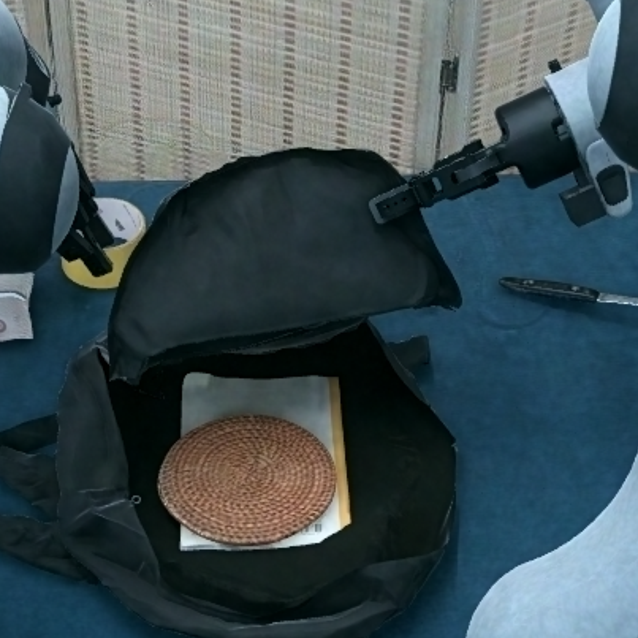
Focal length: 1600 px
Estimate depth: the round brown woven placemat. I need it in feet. 4.6ft
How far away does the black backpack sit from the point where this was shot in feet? 4.4ft
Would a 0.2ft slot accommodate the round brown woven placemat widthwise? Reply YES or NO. NO
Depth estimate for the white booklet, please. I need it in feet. 4.8ft
